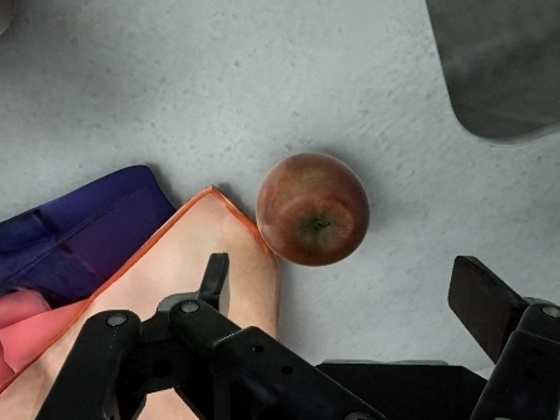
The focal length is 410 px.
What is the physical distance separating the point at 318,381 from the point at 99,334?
5.5 cm

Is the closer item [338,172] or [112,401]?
[112,401]

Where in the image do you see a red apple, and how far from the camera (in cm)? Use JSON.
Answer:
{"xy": [311, 204], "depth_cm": 20.9}

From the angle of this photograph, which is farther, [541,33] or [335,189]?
[541,33]

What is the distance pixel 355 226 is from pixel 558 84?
0.22m

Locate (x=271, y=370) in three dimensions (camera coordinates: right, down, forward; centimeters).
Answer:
(-0.2, 3.2, 8.3)

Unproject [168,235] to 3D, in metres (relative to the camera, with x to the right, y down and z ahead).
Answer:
(-0.071, 0.016, 0.257)

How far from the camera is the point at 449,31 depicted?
14.46 inches

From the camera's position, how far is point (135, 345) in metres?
0.10

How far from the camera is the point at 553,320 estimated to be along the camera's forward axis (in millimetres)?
112

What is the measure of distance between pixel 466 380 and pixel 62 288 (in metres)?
0.27

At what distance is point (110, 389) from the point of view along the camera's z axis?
0.278 ft

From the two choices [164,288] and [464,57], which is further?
[464,57]

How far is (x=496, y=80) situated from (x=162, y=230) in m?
0.31

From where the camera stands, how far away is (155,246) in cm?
25.7

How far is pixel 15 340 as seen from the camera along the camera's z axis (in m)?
0.27

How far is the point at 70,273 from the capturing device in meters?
0.27

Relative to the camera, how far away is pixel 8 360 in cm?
27.7
